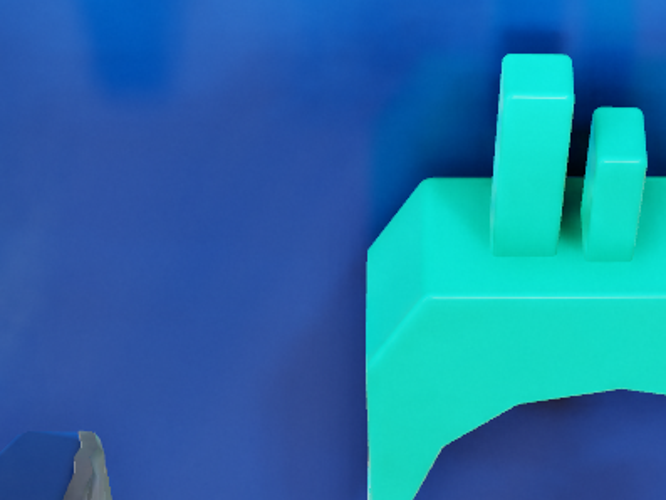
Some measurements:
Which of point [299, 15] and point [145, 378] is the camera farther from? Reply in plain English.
I'd go with point [145, 378].

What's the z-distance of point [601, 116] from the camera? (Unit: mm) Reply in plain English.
136 mm or so.

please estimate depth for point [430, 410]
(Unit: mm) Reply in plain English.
I'd say 146 mm.

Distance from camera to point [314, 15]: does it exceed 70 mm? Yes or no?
yes

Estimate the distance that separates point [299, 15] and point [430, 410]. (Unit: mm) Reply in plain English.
~26 mm

